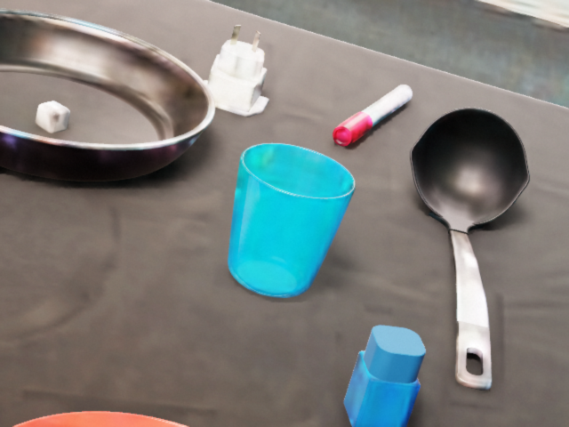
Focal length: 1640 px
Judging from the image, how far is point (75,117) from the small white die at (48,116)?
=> 4.1 cm
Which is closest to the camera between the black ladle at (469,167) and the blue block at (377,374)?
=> the blue block
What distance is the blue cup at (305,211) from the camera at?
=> 101.9 cm
